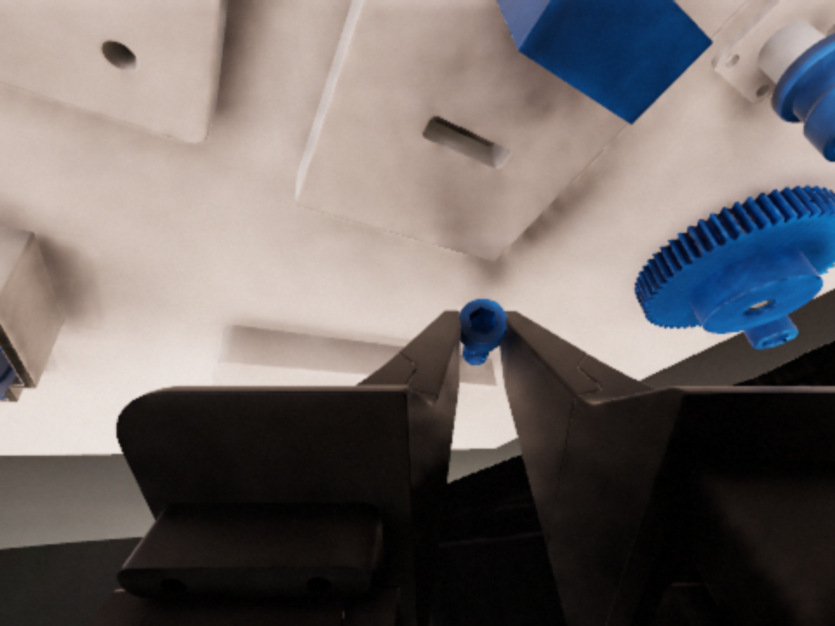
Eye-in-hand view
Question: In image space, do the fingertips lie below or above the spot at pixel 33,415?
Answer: above

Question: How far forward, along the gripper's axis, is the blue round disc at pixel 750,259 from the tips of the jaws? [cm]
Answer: approx. 1.0 cm

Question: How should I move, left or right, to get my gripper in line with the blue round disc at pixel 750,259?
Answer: right

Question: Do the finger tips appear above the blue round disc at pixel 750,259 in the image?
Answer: no

